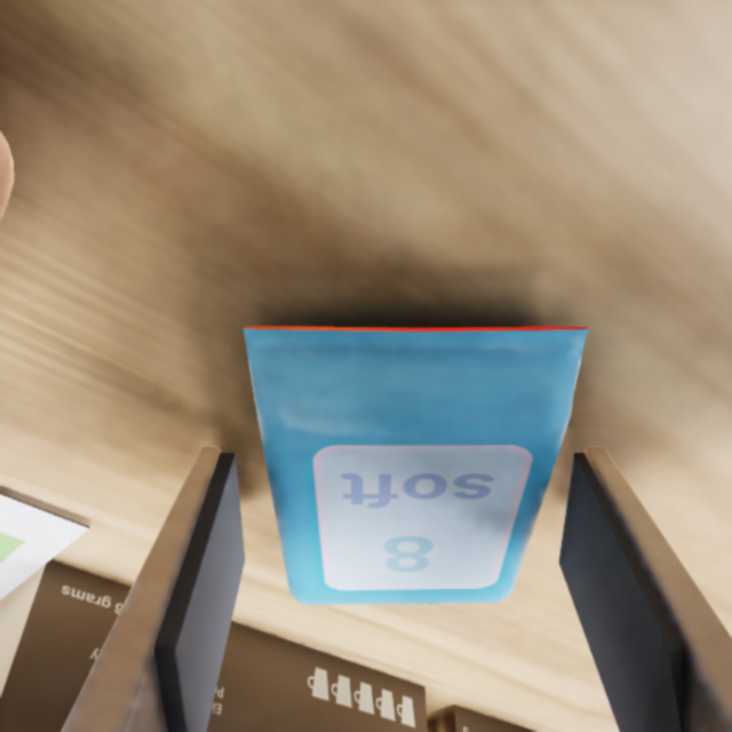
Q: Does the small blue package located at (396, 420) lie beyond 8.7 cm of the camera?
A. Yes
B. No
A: A.
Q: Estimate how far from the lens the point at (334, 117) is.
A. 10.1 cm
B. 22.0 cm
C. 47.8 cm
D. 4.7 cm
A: A.
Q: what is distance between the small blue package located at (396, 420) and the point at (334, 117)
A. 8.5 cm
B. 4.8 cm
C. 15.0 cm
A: B.
